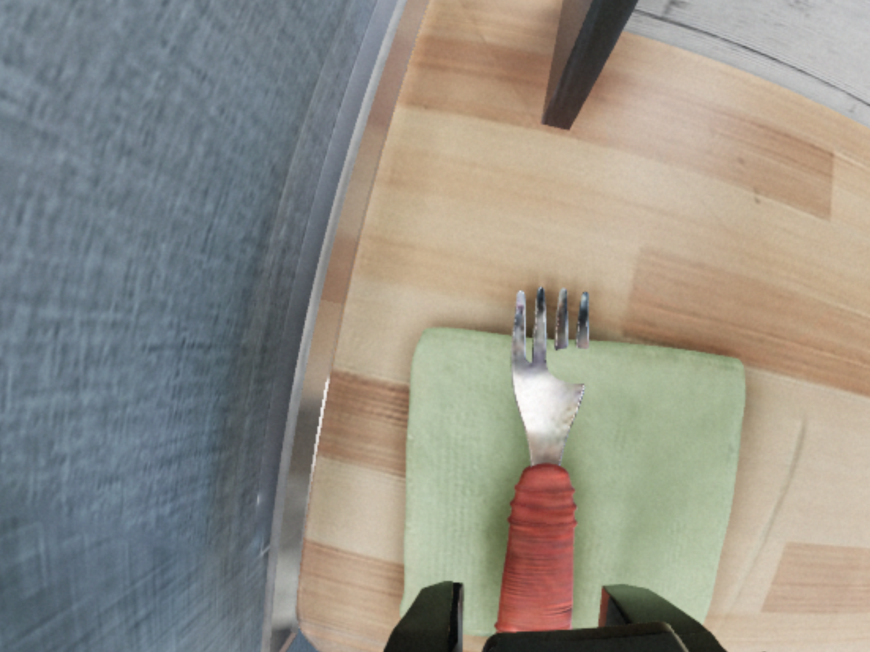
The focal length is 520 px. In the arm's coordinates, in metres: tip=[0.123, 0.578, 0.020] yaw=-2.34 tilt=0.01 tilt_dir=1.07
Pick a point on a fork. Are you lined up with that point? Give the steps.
Fork: at (545, 607)
Going straight down, the gripper lands at: (529, 595)
Gap right in the picture ≈ 0.004 m
Gap up in the picture ≈ -0.004 m
Picture right, in the arm's axes = (cos(yaw), sin(yaw)) = (cos(-2.34), sin(-2.34)) = (-0.696, -0.718)
Picture up, in the arm's axes = (-sin(yaw), cos(yaw)) = (0.718, -0.696)
Move = gap right × picture right + gap up × picture up = 0.004 × (-0.696, -0.718) + (-0.004) × (0.718, -0.696) = (-0.006, 0.000) m
Target = tip + move = (0.123, 0.578) + (-0.006, 0.000) = (0.117, 0.578) m
Distance to move = √((-0.006)² + 0.000²) = 0.006 m
Lined up (within 0.02 m)? 0.006 < 0.02, so yes
